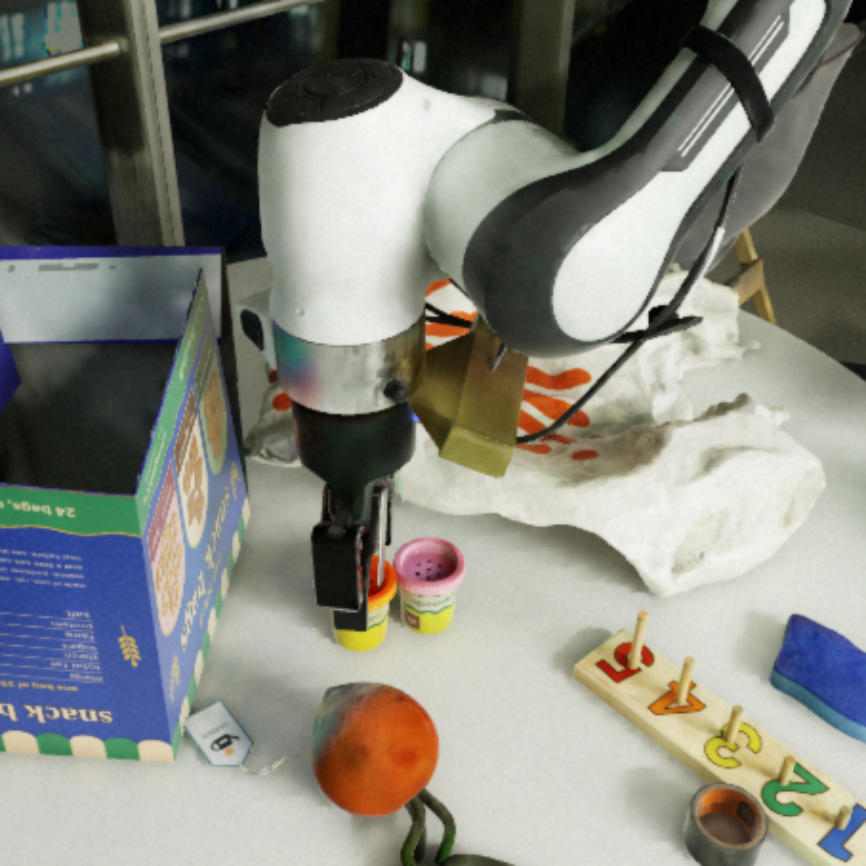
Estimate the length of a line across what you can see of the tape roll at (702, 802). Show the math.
True size ≈ 4.5 cm
Edges: (686, 818), (764, 840)
Size in pixels = √((764 - 686)² + (840 - 818)²) = 81 px
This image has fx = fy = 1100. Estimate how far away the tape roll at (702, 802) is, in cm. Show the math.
Depth = focal length × true size / size in pixels = 1100 × 4.5 / 81 = 61.1 cm
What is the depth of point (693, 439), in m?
0.835
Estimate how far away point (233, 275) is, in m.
1.196
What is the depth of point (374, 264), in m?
0.571
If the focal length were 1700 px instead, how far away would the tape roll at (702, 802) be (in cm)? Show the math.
Depth = focal length × true size / size in pixels = 1700 × 4.5 / 81 = 94.4 cm
